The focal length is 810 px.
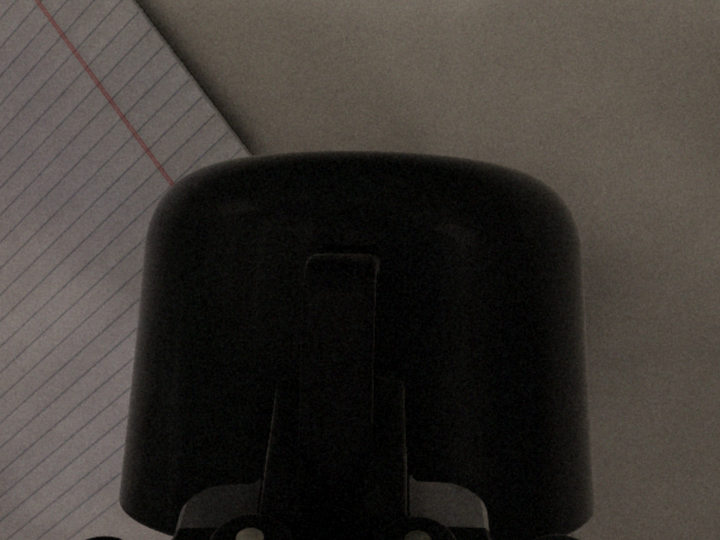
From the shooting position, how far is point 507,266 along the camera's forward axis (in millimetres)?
177

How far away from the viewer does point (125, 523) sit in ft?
1.157

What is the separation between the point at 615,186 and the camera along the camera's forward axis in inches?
10.86

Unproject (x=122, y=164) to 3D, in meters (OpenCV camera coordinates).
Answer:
(-0.097, -0.043, 0.330)

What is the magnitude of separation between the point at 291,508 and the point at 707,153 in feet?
0.668

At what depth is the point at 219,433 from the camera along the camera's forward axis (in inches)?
6.76

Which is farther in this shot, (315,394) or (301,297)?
(301,297)

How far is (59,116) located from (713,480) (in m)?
0.289

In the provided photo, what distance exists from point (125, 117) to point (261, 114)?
5.7cm

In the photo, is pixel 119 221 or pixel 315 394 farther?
pixel 119 221

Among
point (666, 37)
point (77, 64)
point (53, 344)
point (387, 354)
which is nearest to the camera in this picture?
point (387, 354)

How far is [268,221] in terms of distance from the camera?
0.173 metres

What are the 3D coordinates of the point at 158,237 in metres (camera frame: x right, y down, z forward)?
(-0.049, -0.008, 0.196)

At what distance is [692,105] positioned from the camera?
0.265 meters

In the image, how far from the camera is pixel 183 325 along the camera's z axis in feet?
0.597

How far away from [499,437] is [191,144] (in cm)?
19.5

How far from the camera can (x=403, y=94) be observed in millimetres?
296

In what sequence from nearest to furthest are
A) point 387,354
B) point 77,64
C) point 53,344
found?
point 387,354
point 77,64
point 53,344

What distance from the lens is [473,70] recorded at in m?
0.287

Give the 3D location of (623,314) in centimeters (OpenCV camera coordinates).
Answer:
(9.2, 1.6, 28.1)

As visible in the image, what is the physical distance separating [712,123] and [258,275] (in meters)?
0.173

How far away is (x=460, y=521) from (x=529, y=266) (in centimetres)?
7.3

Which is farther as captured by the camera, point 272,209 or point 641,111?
point 641,111
